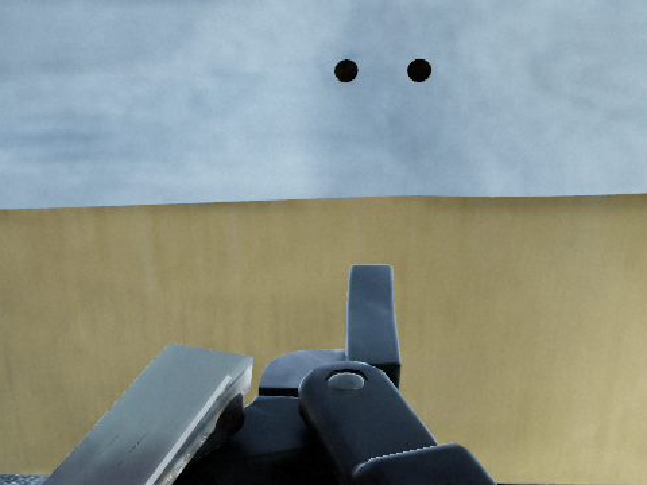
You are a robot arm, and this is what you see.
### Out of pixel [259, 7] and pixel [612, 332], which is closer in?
Pixel [259, 7].

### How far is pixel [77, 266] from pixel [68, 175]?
3 cm.

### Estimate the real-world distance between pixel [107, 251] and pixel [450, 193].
11 cm.

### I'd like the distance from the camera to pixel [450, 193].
31 cm.

